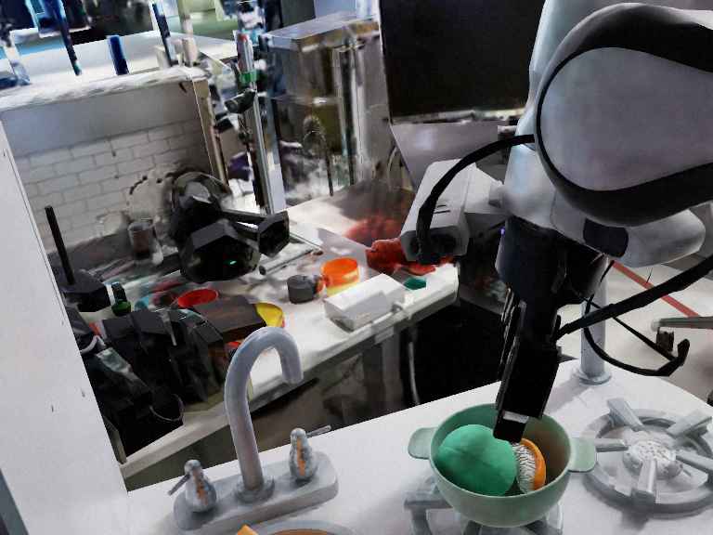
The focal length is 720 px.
In this picture, how far from the camera is the spot at pixel (448,254)?
A: 0.210 metres
B: 0.450 metres
C: 0.098 metres
D: 0.964 metres
B
In this picture, how far from the camera is the spot at pixel (593,377)?
A: 2.242 metres
B: 0.795 metres
C: 1.335 metres
B
In this picture, how far from the camera is the tap spout near (248,350)?
A: 0.962 metres
B: 0.427 metres
C: 0.285 metres
D: 0.641 metres
D
In this picture, how far from the camera is the tap knob near (196,479)?
A: 0.311 metres
B: 1.378 metres
C: 0.148 metres
D: 0.654 metres
D
In this picture, how far from the camera is the spot at pixel (419,502)?
A: 0.636 metres
B: 0.367 metres
A
In this picture, how far from the camera is the spot at pixel (513,319)?
A: 1.075 metres
B: 0.522 metres
B
